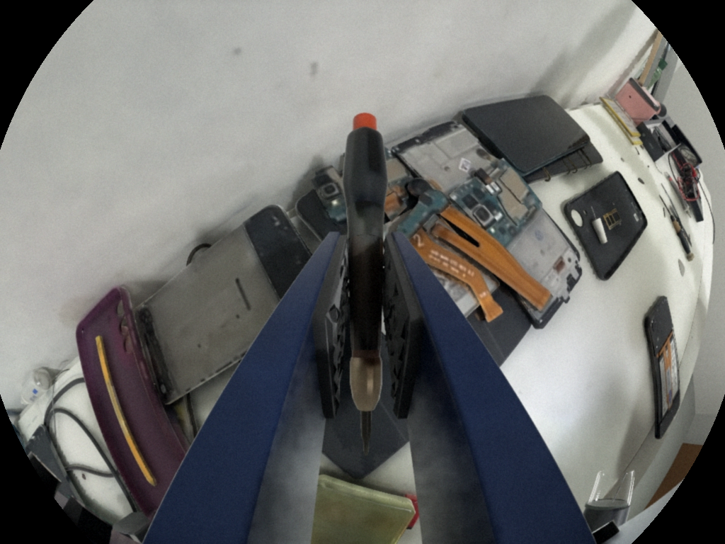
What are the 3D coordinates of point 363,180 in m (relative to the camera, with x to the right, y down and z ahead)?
(0.000, -0.031, 0.087)

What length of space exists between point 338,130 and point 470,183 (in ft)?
0.301

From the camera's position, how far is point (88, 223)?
8.2 cm

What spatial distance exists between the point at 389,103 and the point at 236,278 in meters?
0.144

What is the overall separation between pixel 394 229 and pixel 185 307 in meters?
0.135

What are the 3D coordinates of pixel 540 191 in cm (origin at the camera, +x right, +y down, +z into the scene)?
(15.2, -6.8, 18.2)

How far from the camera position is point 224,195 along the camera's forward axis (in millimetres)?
142

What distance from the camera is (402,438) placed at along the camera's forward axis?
0.416 ft

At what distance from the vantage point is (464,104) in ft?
0.597

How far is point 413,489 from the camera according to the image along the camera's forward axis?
0.122 meters

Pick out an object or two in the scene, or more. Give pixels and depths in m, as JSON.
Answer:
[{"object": "main board", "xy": [491, 207], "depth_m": 0.154}, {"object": "dark phone", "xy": [551, 135], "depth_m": 0.181}, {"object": "black back cover", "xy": [607, 264], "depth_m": 0.166}, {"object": "open black phone", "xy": [653, 337], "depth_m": 0.142}, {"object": "red capped screwdriver", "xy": [366, 224], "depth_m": 0.085}]

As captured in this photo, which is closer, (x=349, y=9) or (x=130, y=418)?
(x=349, y=9)

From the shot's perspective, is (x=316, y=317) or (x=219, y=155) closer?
(x=316, y=317)

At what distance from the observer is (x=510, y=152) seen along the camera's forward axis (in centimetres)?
16.8

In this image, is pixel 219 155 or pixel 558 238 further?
pixel 558 238

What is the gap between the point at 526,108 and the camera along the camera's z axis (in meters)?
0.191

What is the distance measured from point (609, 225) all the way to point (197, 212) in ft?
1.155

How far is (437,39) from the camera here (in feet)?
0.348
